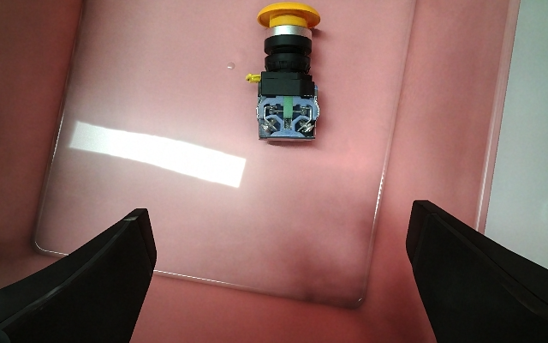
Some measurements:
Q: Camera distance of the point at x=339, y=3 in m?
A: 0.248 m
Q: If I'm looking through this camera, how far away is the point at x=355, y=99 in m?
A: 0.246 m
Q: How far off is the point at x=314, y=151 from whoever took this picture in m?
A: 0.244 m
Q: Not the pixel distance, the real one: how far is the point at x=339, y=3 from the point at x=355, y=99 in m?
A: 0.064 m
